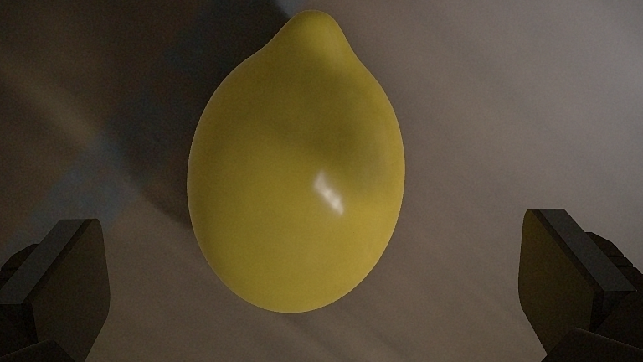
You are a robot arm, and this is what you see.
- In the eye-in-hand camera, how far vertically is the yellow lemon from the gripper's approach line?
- Up by 0.6 centimetres
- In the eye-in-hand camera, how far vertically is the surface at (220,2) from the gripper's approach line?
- Up by 4.2 centimetres
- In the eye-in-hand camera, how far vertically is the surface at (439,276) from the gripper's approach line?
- Down by 5.4 centimetres
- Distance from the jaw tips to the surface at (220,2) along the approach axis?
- Around 8.8 centimetres
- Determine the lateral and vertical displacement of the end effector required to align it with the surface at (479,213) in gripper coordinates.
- Right by 5.7 centimetres, down by 2.9 centimetres
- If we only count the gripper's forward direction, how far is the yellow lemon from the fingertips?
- Around 2.7 centimetres
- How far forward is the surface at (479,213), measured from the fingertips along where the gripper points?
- Around 8.9 centimetres
